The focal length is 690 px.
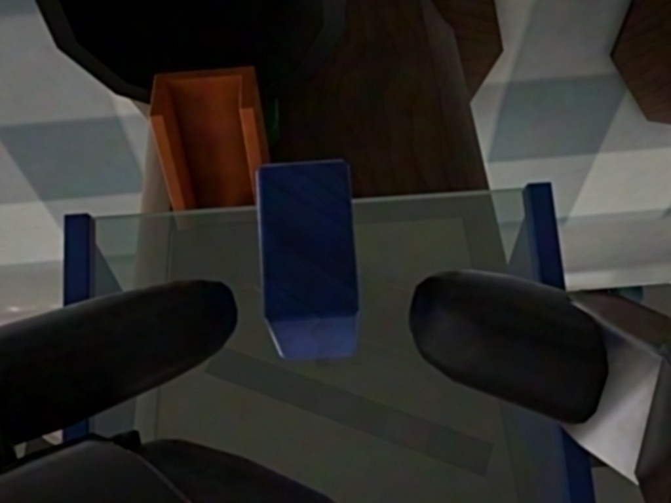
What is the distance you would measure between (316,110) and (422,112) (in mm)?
29

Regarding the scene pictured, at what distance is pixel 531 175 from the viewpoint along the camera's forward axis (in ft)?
1.129

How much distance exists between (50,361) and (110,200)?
276mm

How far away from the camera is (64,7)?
0.468ft

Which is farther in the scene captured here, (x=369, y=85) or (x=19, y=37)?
(x=19, y=37)

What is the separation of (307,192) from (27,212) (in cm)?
29.0

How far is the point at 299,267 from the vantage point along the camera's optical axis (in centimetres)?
9.2

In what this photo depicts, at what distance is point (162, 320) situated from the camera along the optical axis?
0.087 m

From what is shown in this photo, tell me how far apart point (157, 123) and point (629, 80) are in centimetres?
21.5

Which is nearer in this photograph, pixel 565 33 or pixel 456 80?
pixel 456 80

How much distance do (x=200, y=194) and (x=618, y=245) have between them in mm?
315

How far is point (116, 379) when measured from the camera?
81 mm

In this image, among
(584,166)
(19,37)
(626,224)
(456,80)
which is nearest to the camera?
(456,80)

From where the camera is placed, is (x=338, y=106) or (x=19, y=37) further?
(x=19, y=37)

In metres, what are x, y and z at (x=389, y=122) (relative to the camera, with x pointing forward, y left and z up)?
(0.187, -0.015, 0.035)

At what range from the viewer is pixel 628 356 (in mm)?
76

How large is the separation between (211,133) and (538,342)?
0.100m

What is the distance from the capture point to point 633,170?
0.346 meters

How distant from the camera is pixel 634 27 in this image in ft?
0.849

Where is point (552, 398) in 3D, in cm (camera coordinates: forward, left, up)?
(8.2, -2.6, -1.8)

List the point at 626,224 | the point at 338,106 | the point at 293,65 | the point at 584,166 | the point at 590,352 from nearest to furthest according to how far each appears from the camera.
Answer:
the point at 590,352 → the point at 293,65 → the point at 338,106 → the point at 584,166 → the point at 626,224

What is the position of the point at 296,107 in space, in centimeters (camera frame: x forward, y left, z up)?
(19.1, 1.1, 4.0)

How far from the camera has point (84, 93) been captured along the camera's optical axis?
0.277 m
